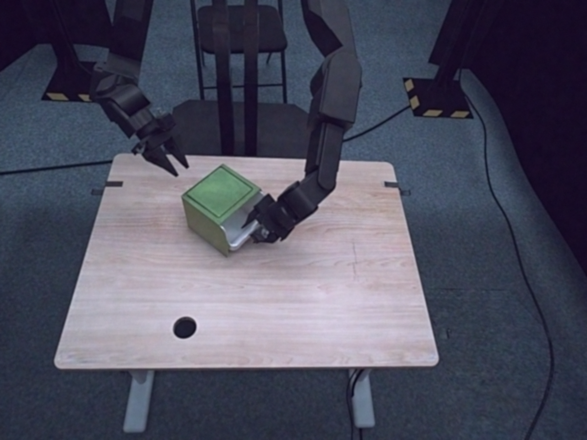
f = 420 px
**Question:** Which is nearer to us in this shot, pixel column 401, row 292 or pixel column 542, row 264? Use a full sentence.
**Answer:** In this photo, of pixel column 401, row 292 and pixel column 542, row 264, the one closer to the camera is pixel column 401, row 292.

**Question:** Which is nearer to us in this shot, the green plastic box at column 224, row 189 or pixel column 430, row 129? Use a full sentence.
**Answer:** In this photo, of the green plastic box at column 224, row 189 and pixel column 430, row 129, the one closer to the camera is the green plastic box at column 224, row 189.

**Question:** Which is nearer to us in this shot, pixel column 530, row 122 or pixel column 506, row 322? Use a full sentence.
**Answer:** In this photo, of pixel column 530, row 122 and pixel column 506, row 322, the one closer to the camera is pixel column 506, row 322.

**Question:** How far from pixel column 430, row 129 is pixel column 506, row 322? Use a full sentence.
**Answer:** As the crow flies, pixel column 506, row 322 to pixel column 430, row 129 is 1.11 metres.

